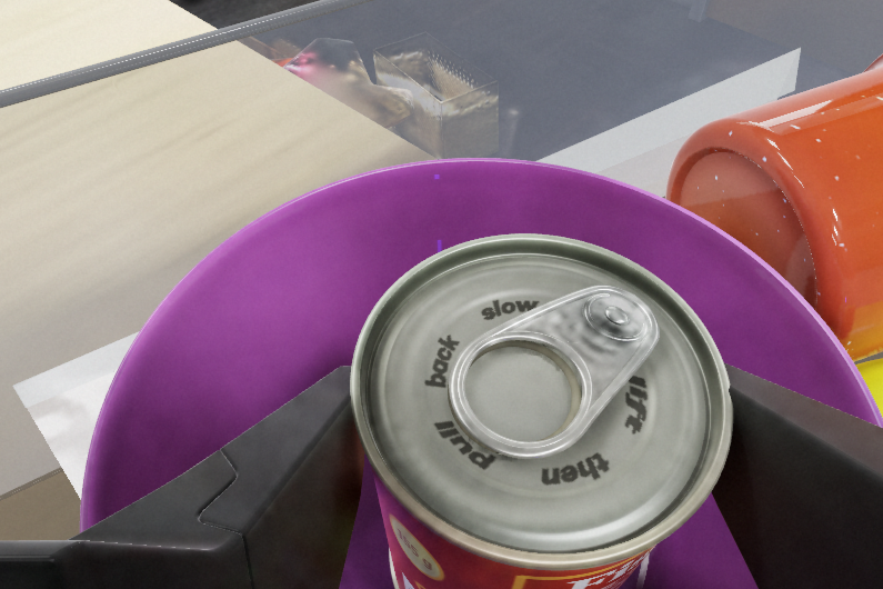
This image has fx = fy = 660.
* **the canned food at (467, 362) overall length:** 0.073 m
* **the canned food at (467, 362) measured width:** 0.052 m
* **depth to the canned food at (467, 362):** 0.098 m
